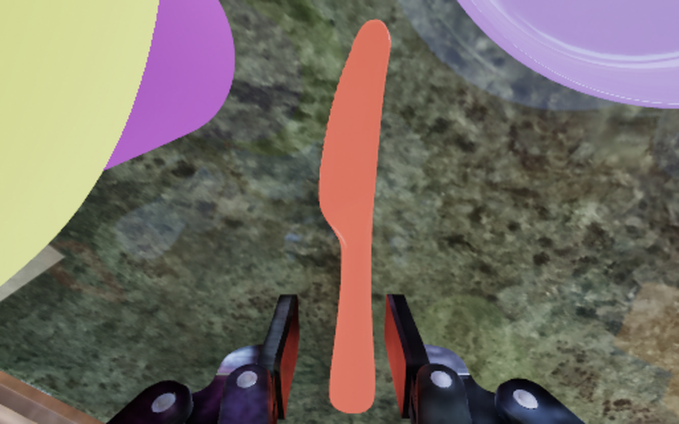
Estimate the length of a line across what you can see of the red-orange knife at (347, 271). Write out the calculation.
Physical size ≈ 16.4 cm
Endpoints: (341, 410), (358, 31)
Apparent size = sqrt((358 - 341)^2 + (410 - 31)^2) = 379 px
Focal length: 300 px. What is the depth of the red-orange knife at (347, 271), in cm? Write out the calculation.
Distance = focal length * physical size / apparent size = 300 * 16.4 / 379 = 13.0 cm
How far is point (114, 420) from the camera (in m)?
0.07
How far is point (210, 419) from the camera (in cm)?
7.5
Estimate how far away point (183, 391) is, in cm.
7.6
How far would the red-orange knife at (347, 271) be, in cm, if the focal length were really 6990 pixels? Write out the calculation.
Distance = focal length * physical size / apparent size = 6990 * 16.4 / 379 = 302.5 cm
